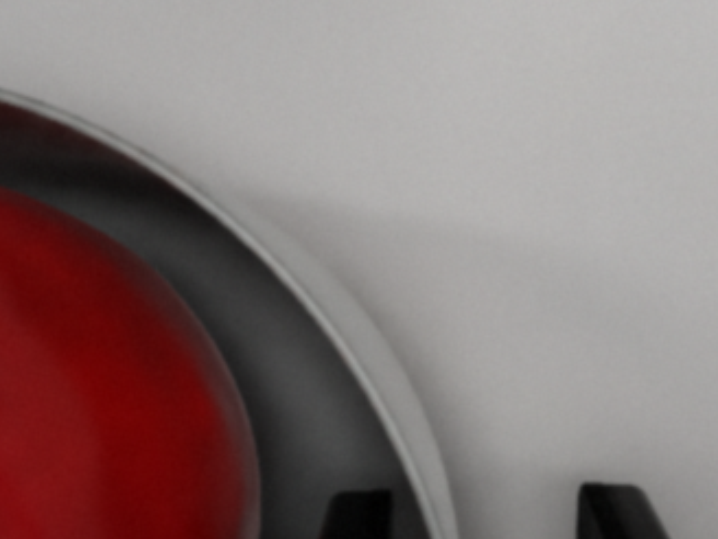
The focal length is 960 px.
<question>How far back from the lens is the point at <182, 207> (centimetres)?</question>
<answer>12.8 cm</answer>
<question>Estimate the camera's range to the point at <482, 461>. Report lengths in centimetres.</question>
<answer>12.7 cm</answer>
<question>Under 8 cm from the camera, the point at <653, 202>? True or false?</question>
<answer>False</answer>
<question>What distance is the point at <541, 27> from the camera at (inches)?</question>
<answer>4.7 in</answer>
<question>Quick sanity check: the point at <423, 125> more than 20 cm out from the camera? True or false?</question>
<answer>False</answer>
